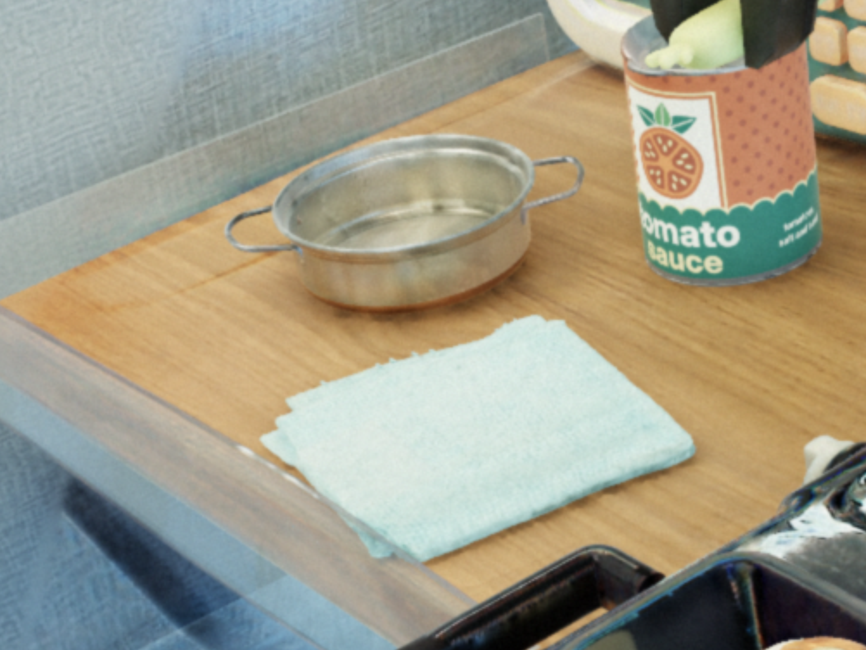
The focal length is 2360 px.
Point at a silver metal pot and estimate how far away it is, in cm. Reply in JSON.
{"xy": [375, 208], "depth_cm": 92.5}
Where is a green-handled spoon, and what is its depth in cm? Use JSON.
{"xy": [706, 44], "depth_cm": 71.8}
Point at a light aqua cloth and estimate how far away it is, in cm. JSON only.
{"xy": [491, 441], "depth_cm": 75.5}
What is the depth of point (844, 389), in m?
0.77
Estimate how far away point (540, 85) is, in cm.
102.9
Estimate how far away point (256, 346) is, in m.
0.85
